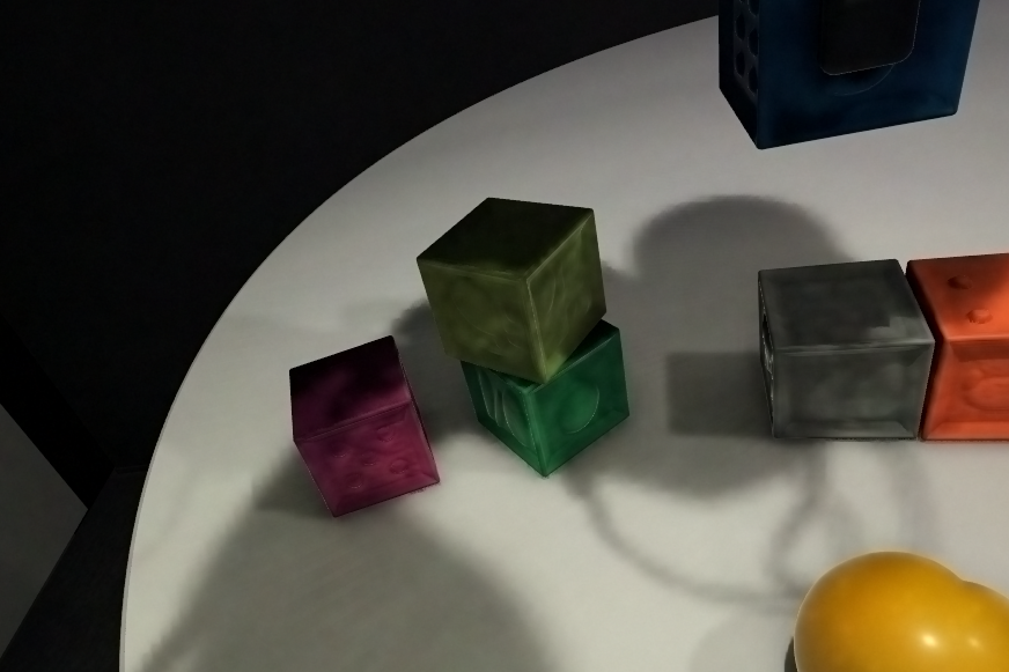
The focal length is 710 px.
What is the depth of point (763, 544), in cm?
27.0
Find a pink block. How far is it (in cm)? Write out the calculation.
Pixel: (351, 455)
Edge pixels: (332, 355), (382, 501)
Span in the image = sqrt((382 - 332)^2 + (501 - 355)^2) = 154 px
Actual span: about 7.4 cm
Distance from the camera = focal length * actual span / span in the image = 710 * 7.4 / 154 = 34.1 cm
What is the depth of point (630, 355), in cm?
37.4
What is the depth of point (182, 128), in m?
1.069
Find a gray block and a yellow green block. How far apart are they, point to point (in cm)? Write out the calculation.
Gray block: at (825, 344), depth: about 27.3 cm
Yellow green block: at (521, 318), depth: about 27.9 cm
Difference in the image plane: about 11.7 cm
Depth difference = 27.9 - 27.3 = 0.6 cm
Total distance = sqrt(difference in the image plane^2 + depth difference^2) = sqrt(11.7^2 + 0.6^2) = 11.7 cm
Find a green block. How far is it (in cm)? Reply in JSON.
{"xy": [562, 426], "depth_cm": 31.6}
